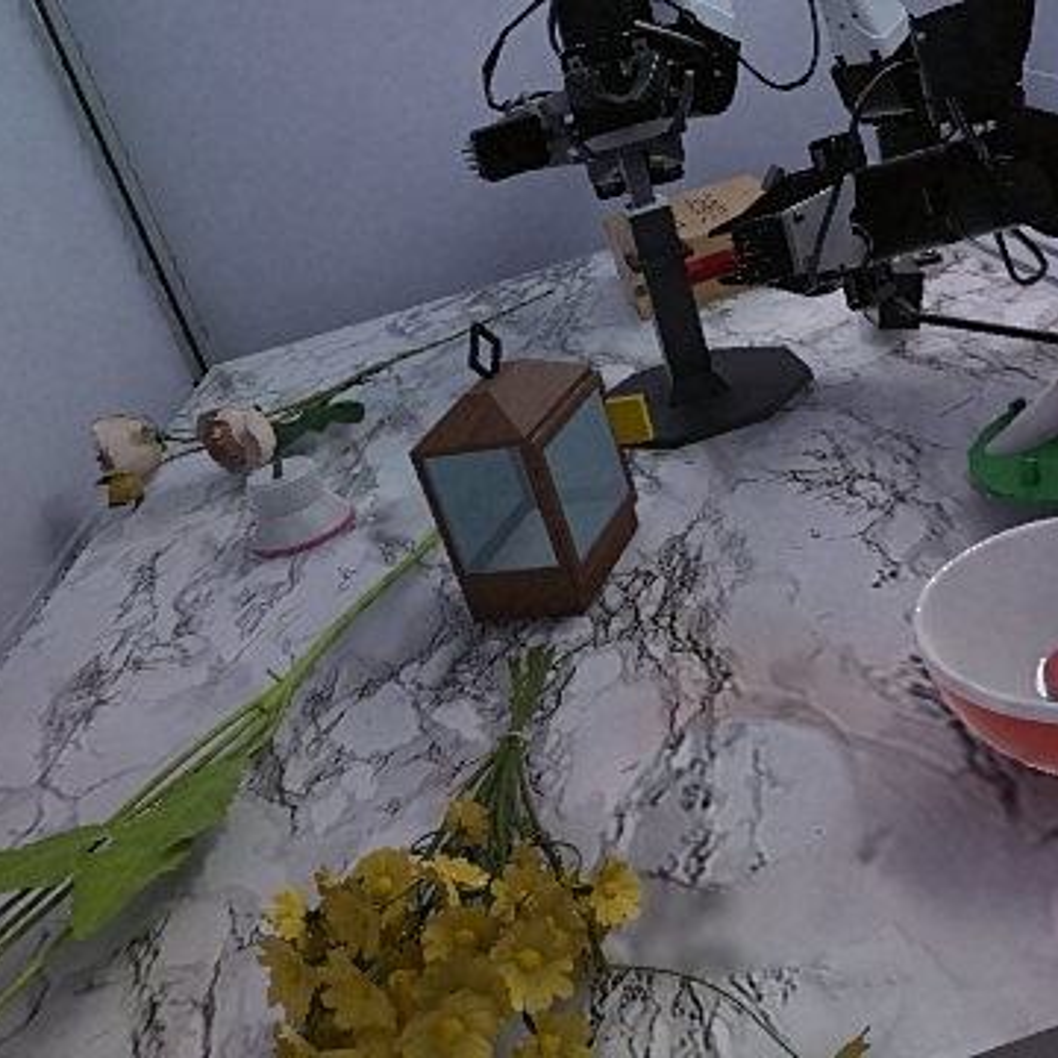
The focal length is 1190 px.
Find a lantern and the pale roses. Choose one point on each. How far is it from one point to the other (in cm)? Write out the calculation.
Lantern: at (492, 471), depth ≈ 55.2 cm
Pale roses: at (124, 439), depth ≈ 87.2 cm
Difference in the image plane ≈ 32.3 cm
Depth difference = 87.2 - 55.2 = 32.0 cm
Total distance = √(difference in the image plane² + depth difference²) = √(32.3² + 32.0²) = 45.5 cm
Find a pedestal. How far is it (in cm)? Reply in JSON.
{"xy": [727, 389], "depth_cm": 78.6}
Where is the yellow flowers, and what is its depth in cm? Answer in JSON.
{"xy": [362, 985], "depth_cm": 32.5}
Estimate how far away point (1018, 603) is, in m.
0.441
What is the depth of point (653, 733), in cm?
47.8
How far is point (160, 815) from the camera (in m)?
0.470
